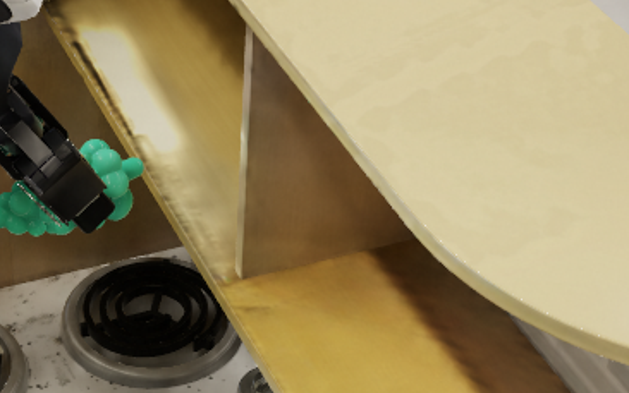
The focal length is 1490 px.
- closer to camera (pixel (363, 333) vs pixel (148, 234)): pixel (363, 333)
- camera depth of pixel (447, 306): 777 mm
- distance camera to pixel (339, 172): 767 mm
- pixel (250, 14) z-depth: 658 mm
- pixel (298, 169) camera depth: 753 mm
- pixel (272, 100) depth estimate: 720 mm
